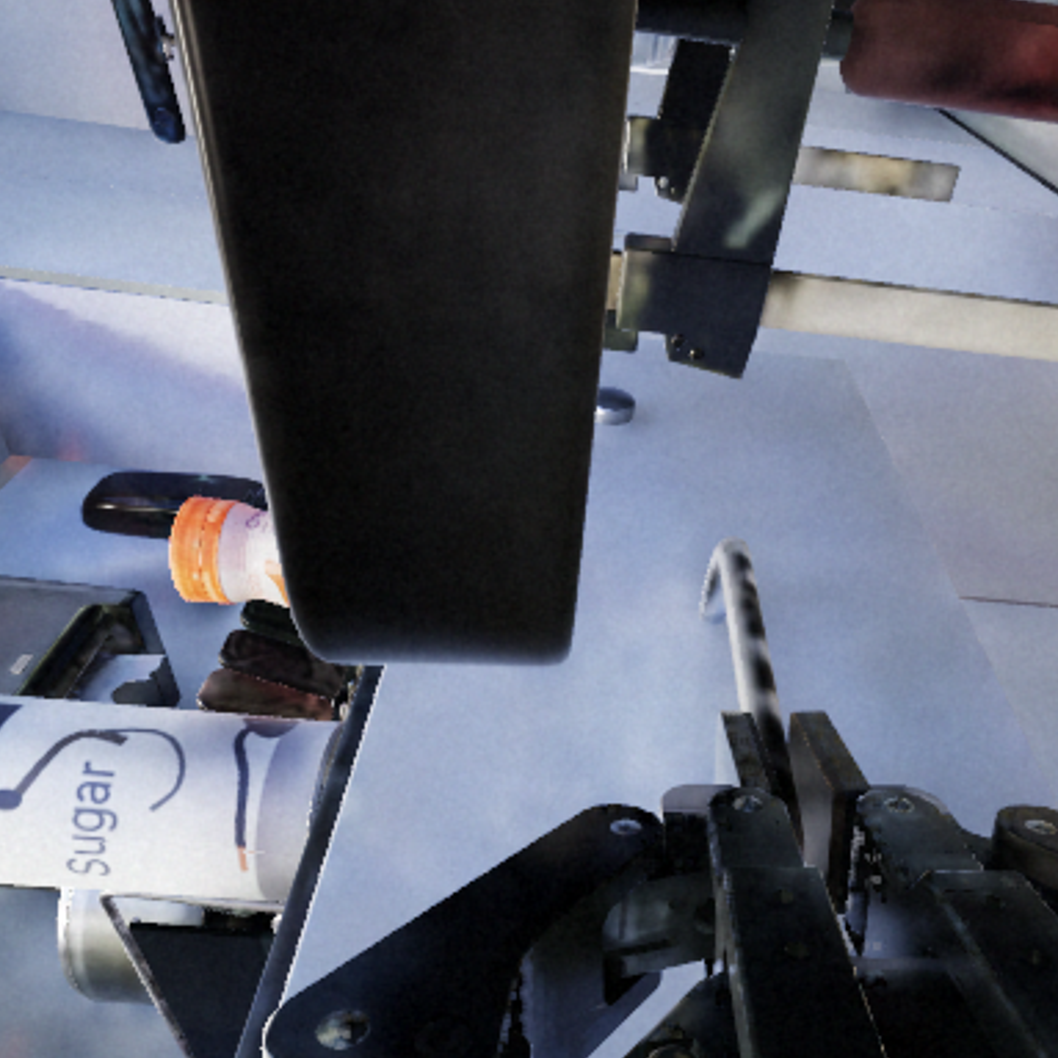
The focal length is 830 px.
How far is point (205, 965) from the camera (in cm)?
53.4
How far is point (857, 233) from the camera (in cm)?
104.0
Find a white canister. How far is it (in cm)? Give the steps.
Location: (9, 819)
Edge pixels: (80, 889), (95, 701)
Size in the image = √((95 - 80)² + (889 - 701)²) = 189 px
Real size ≈ 7.5 cm
Distance = focal length × real size / size in the image = 830 × 7.5 / 189 = 32.9 cm
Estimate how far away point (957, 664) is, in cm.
23.3
